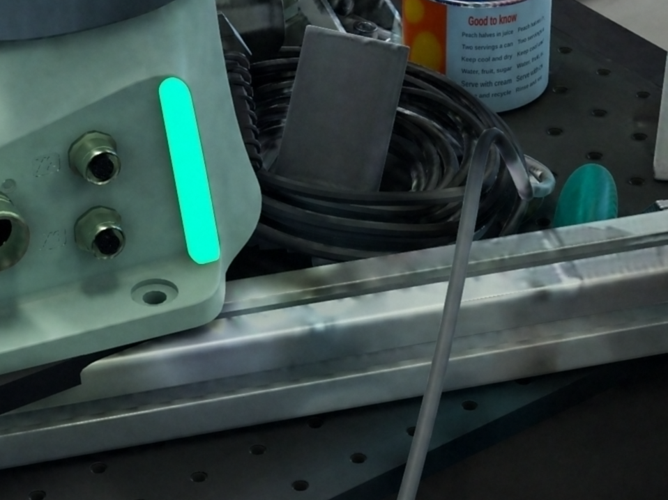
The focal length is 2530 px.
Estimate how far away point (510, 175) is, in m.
0.997
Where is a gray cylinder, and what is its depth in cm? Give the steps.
Pixel: (355, 130)
Endpoints: (290, 100), (393, 122)
Size in the image = sqrt((393 - 290)^2 + (122 - 100)^2) = 105 px
Actual size ≈ 4.2 cm
Depth = focal length * actual size / size in the image = 2530 * 4.2 / 105 = 101.2 cm
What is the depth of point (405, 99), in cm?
104.1
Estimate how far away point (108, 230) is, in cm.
86.9
